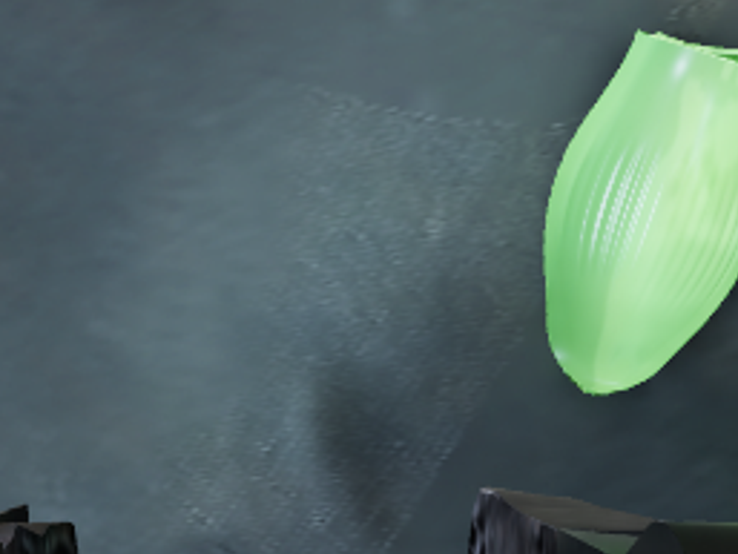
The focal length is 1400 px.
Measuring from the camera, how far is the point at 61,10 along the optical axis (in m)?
0.247

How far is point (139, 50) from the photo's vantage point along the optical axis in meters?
0.248

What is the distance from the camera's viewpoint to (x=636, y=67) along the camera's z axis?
0.807 ft

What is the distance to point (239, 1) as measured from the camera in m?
0.249

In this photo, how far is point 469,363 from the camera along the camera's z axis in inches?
10.10

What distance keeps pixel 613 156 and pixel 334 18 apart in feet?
0.181

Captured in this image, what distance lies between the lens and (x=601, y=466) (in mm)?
260

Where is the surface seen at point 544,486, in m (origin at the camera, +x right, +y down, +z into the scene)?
(0.032, 0.039, 0.259)

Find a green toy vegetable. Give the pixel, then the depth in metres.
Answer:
[667,236], 0.245 metres

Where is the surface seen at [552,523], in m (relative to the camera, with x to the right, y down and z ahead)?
(0.021, 0.028, 0.160)

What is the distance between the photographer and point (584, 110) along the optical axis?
0.835 feet

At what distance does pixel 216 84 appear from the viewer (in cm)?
24.9
